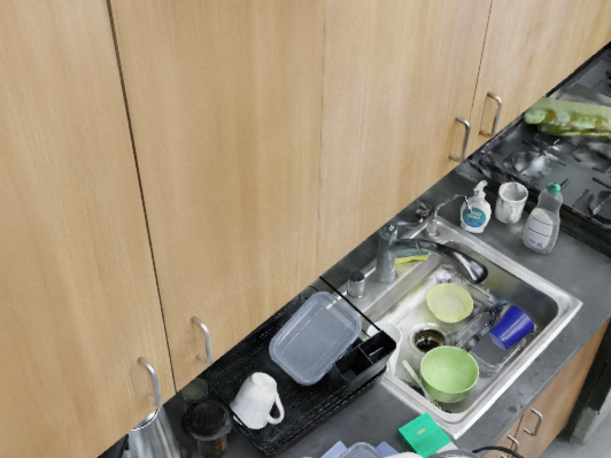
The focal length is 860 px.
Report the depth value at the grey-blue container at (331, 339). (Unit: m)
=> 1.96 m
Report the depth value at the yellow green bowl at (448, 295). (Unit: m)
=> 2.37 m
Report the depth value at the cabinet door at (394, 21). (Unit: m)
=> 1.34 m
